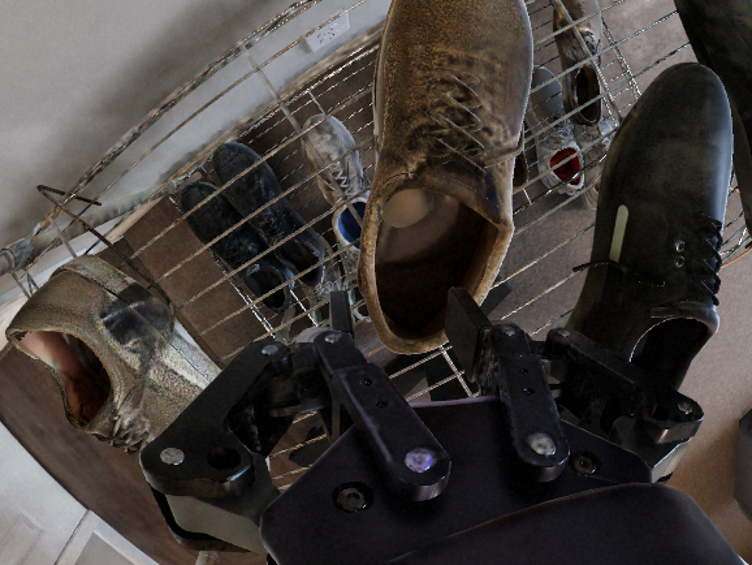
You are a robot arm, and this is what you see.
<question>Quick one: is the black shoe at pixel (677, 194) leftward of the tool tip? Return JSON.</question>
<answer>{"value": false}</answer>
<question>Is the separation between the brown shoe at pixel (433, 35) and the tool tip below 40 cm? Return JSON.</question>
<answer>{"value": true}</answer>
<question>If I'm the end effector, what's the offset to pixel (491, 113) from my fingertips? (Unit: cm) No need to be exact. Return JSON. Count left and up and forward as positive.</question>
<answer>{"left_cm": -6, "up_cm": 9, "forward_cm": 6}</answer>
<question>How far in the gripper's pointing direction does the black shoe at pixel (677, 194) lie beyond the fingertips? (Unit: cm) No need to be exact. Return JSON.</question>
<answer>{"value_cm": 6}</answer>
<question>Vertical offset of the black shoe at pixel (677, 194) w.r.t. gripper axis, gripper frame. (Unit: cm) No need to be exact. Return JSON. Positive means up.</question>
<answer>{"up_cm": 5}</answer>
